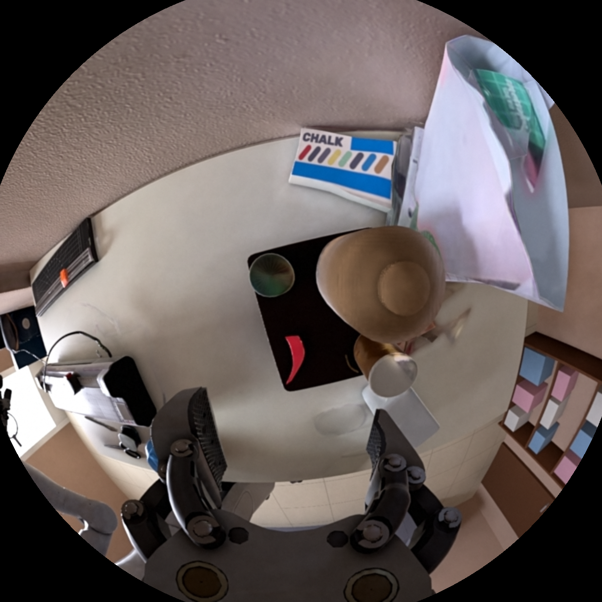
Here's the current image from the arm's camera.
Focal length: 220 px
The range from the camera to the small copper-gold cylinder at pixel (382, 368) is sixteen centimetres.
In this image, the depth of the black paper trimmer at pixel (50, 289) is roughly twenty-seven centimetres.
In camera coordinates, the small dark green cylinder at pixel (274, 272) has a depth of seventeen centimetres.
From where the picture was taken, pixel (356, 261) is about ten centimetres away.
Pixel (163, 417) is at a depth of seven centimetres.
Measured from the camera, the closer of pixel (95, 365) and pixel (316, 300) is pixel (316, 300).
